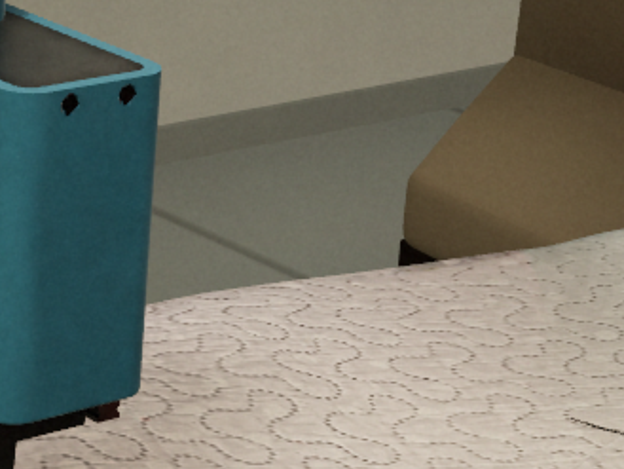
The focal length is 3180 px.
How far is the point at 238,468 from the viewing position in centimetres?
102.9

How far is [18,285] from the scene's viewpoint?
0.74 metres

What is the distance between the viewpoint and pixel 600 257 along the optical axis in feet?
4.29

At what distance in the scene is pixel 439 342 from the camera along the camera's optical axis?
118.3cm

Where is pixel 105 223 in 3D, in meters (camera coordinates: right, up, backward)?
(-0.049, 0.003, -0.754)

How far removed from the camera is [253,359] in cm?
111.9

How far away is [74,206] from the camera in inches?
29.36

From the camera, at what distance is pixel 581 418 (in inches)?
44.30

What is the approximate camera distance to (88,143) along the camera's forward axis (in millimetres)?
743

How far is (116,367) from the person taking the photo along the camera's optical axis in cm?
77.0

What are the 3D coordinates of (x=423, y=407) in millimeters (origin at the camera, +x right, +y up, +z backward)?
(39, -60, -1114)
